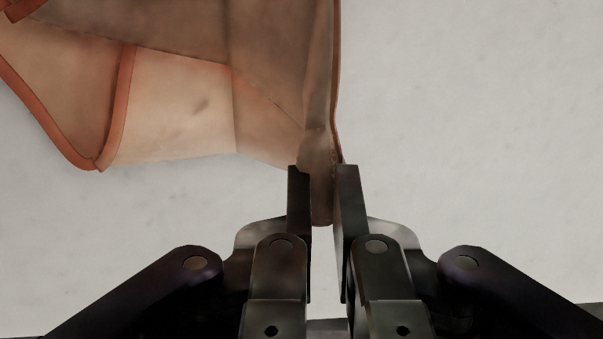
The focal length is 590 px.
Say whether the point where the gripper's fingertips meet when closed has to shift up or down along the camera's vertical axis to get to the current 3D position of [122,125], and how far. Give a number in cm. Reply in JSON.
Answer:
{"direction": "up", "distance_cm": 2.4}

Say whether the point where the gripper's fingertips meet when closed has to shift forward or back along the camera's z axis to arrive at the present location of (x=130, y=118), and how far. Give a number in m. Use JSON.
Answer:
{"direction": "forward", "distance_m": 0.046}

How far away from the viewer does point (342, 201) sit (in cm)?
15.4

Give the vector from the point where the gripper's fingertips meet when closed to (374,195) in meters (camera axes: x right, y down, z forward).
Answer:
(0.031, 0.006, 0.121)

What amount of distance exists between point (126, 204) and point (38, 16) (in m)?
0.08

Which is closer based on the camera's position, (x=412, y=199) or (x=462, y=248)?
(x=462, y=248)

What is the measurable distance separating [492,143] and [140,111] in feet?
0.61

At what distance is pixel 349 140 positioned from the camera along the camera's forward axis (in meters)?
0.28

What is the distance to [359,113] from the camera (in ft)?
0.89

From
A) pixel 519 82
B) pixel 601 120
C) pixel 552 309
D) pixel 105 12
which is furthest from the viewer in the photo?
pixel 601 120

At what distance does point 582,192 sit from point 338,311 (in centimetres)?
17.0

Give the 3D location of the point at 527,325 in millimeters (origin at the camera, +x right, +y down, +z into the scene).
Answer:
(43, 30, 113)

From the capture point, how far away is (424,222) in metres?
0.32

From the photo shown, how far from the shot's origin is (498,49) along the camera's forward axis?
28.8 cm

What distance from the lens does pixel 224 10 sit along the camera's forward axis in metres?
0.22

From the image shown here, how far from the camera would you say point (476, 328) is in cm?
13.3

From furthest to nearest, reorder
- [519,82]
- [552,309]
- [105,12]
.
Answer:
1. [519,82]
2. [105,12]
3. [552,309]

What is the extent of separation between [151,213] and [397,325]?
0.17 meters

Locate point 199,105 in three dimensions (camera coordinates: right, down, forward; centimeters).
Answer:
(-4.0, -2.5, 23.3)

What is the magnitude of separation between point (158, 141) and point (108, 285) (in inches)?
2.90

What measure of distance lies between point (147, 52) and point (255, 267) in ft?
0.40

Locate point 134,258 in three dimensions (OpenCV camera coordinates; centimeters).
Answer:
(-7.3, 3.9, 25.9)

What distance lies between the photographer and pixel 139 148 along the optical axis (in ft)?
0.76

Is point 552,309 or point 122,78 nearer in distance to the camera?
point 552,309

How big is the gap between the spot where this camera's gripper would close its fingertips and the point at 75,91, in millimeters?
102

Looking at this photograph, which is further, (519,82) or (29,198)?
(519,82)

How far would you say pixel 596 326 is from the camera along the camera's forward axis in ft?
0.36
